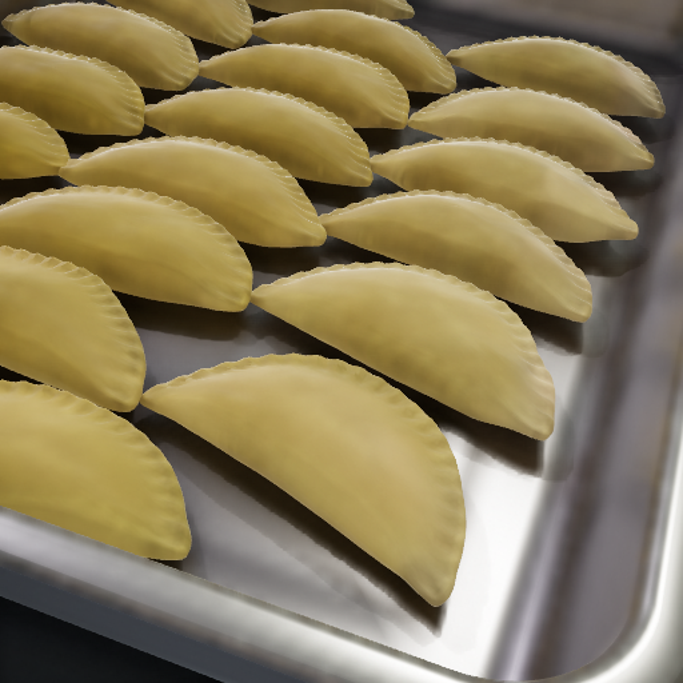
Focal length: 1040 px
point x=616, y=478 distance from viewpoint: 220 mm
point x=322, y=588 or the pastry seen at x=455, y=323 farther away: The pastry seen at x=455, y=323
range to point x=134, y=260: 270 mm
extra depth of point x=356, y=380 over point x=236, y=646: 94 mm
